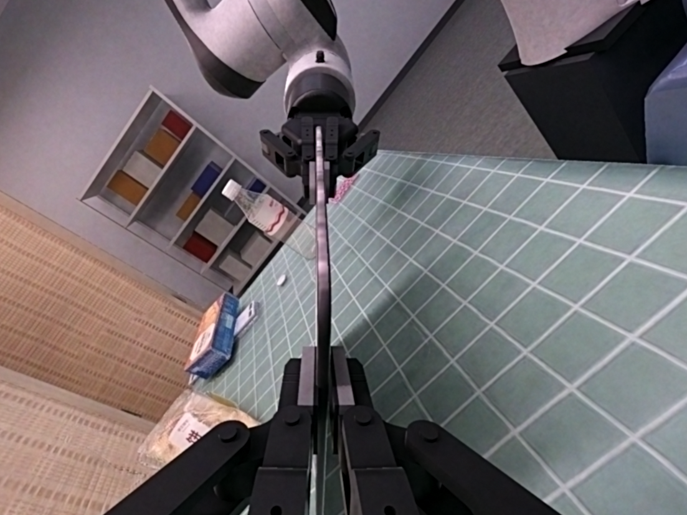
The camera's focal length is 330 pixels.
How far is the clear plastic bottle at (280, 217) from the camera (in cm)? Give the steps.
Physical size ≈ 6.2 cm
Edge pixels: (269, 234), (287, 208)
Apparent size = √((287 - 269)² + (234 - 208)²) = 32 px
Distance = focal length × physical size / apparent size = 330 × 6.2 / 32 = 63.9 cm
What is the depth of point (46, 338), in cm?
88.4
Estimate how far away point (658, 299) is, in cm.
20.5
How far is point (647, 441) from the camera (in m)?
0.17
